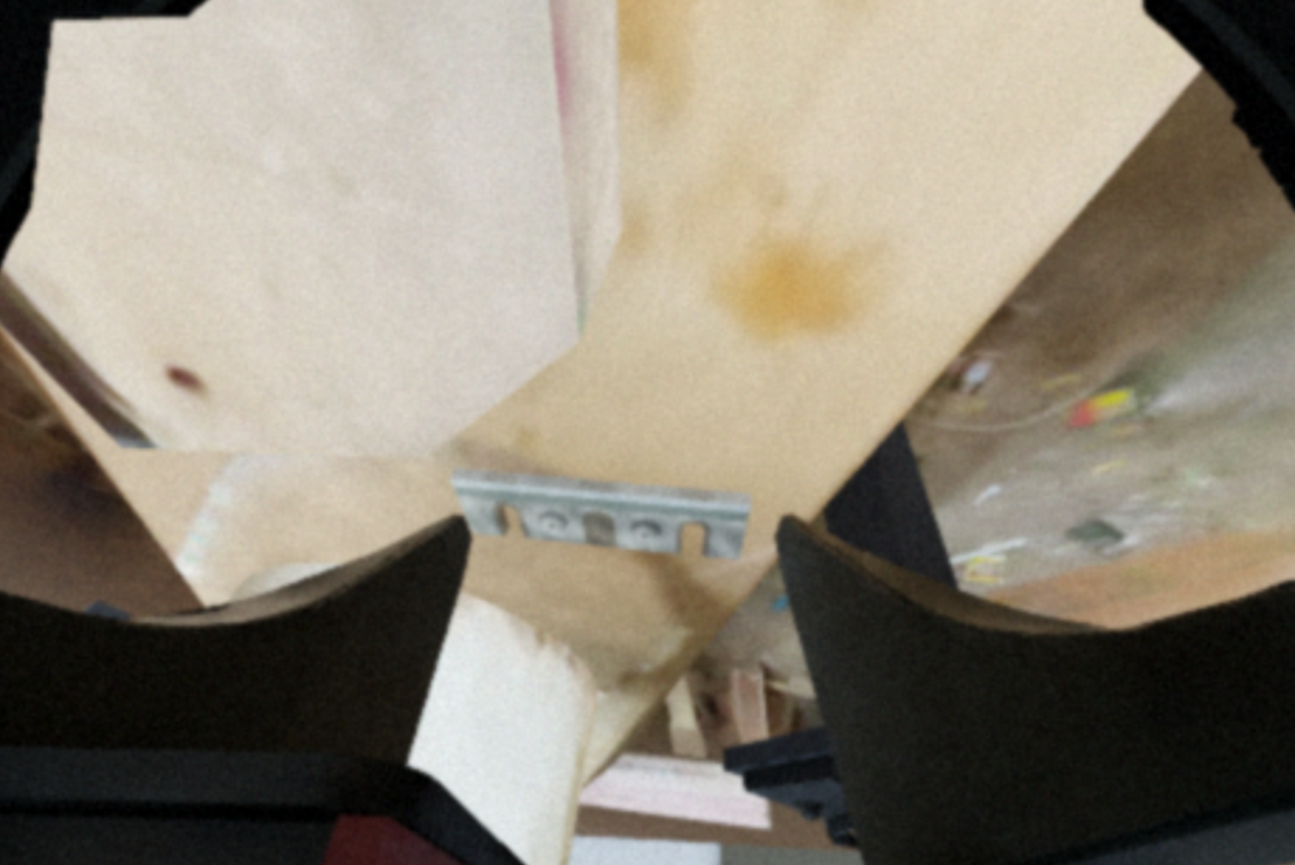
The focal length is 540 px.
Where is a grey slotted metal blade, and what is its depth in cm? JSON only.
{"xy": [578, 505], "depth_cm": 15.5}
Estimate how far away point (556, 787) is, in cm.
20.5
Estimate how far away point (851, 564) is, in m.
0.103
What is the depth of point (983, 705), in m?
0.066
